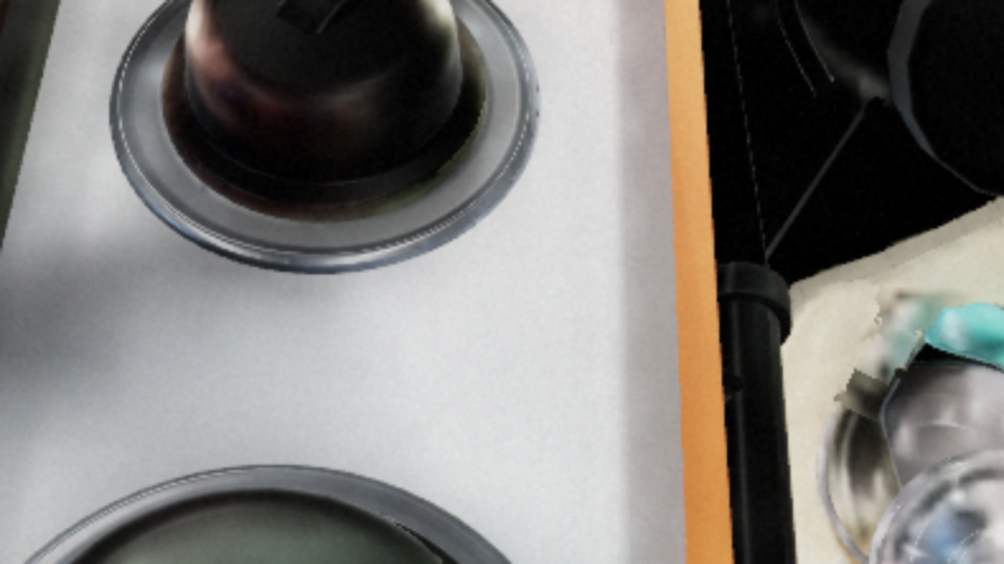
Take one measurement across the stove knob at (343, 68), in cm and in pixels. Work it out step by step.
Physical span ≈ 3.8 cm
Edges: (165, 128), (467, 28)
Span in pixels = √((467 - 165)² + (128 - 28)²) = 318 px
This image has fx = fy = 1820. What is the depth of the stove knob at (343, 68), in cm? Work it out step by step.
Distance = focal length · physical span / span in pixels = 1820 · 3.8 / 318 = 21.7 cm
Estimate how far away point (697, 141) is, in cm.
23.2
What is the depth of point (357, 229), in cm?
20.5
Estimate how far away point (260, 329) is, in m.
0.198
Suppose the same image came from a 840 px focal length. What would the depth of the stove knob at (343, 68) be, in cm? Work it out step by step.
Distance = focal length · physical span / span in pixels = 840 · 3.8 / 318 = 10.0 cm
